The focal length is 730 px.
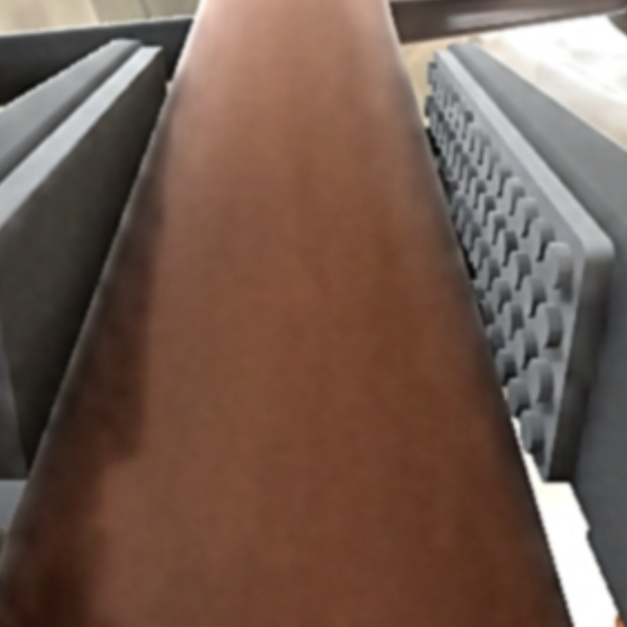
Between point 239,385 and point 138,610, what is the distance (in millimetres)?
16

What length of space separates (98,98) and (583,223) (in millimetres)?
51

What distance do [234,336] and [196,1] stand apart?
73.4 centimetres

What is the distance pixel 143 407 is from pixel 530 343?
0.03 m

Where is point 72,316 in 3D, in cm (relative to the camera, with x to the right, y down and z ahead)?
(-2.1, 0.0, 6.5)

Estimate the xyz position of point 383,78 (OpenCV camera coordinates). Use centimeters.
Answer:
(0.9, -3.2, 9.5)

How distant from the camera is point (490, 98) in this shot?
0.08 m

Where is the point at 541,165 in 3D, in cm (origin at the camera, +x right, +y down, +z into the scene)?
(1.9, -1.2, 6.0)

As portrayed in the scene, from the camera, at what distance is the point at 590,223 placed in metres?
0.05

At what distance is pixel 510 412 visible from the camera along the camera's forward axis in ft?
0.21

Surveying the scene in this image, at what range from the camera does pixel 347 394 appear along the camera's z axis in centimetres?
5.5

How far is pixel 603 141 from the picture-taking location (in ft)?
0.21

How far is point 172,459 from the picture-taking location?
0.05 metres

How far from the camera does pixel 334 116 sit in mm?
83

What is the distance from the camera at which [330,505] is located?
0.160ft

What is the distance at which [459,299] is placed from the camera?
0.07m

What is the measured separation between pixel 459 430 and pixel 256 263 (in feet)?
0.07
